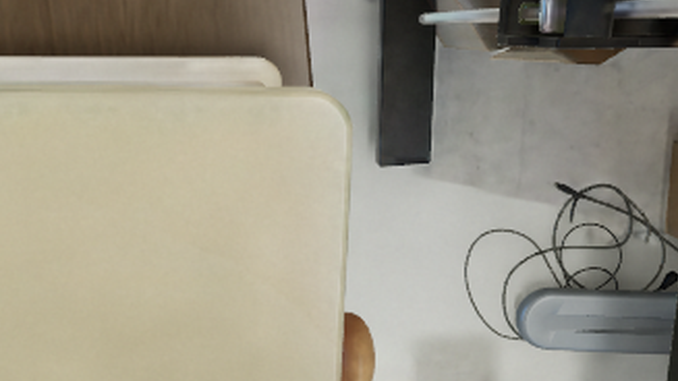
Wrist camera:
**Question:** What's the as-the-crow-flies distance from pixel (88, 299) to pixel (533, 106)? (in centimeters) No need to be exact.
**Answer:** 92 cm

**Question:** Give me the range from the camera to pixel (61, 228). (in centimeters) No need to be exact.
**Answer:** 12 cm

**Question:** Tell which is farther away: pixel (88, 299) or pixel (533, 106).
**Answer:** pixel (533, 106)

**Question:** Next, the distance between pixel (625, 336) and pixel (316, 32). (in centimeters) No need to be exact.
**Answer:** 56 cm

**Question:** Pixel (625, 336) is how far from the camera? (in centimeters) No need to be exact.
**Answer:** 103 cm

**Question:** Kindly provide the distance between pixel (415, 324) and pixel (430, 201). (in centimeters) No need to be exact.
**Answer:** 17 cm

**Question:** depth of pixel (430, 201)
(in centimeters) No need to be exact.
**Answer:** 99 cm

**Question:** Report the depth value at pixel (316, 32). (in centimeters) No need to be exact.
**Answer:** 92 cm

